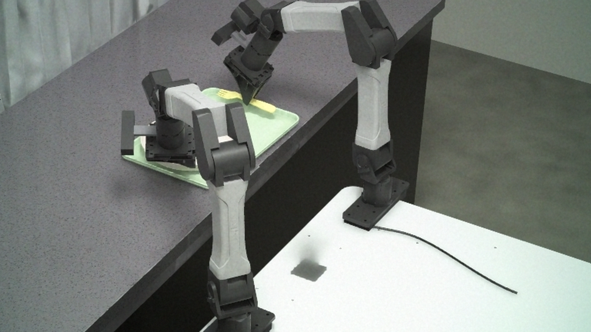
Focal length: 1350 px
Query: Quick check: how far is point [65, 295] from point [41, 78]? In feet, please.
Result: 2.8ft
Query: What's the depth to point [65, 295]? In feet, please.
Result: 8.4ft
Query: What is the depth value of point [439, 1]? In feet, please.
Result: 12.2ft
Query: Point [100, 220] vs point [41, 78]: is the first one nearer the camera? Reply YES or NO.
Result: YES
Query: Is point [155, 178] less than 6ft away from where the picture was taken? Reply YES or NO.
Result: NO
